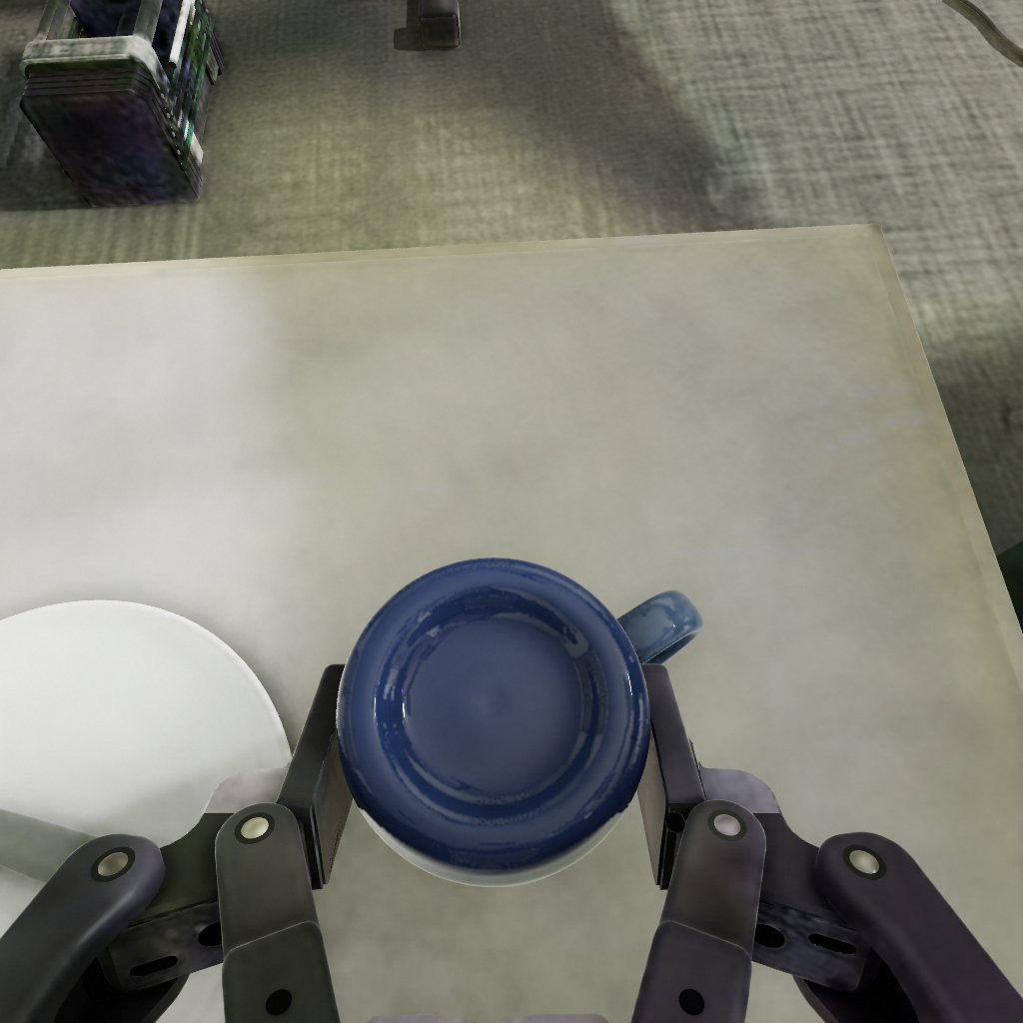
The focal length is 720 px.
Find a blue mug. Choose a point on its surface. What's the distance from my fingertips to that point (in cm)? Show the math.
Where the fingertips would meet: pixel (497, 687), depth ≈ 15.8 cm
Blue mug: pixel (501, 659), depth ≈ 13.1 cm
Ahead = object depth − fingertip depth = 13.1 − 15.8 = -2.7 cm
Right of the fingertips ≈ 0.1 cm
Down from the fingertips ≈ -1.2 cm
Straight-line distance = √(ahead² + right² + down²) = √((-2.7)² + 0.1² + (-1.2)²) = 3.0 cm
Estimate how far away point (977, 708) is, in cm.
21.8
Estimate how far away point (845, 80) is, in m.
0.988
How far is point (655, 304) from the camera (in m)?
0.283
